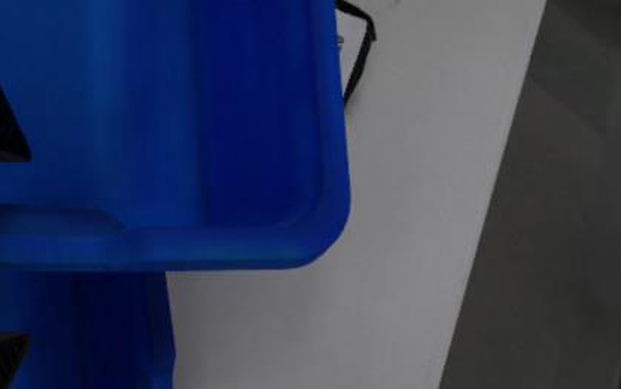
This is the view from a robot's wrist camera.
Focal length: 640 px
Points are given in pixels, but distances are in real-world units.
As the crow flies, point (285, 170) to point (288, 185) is 0.6 cm.
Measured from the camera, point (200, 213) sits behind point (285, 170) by 3.8 cm.
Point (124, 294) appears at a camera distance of 30.7 cm.
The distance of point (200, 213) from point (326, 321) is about 17.3 cm.
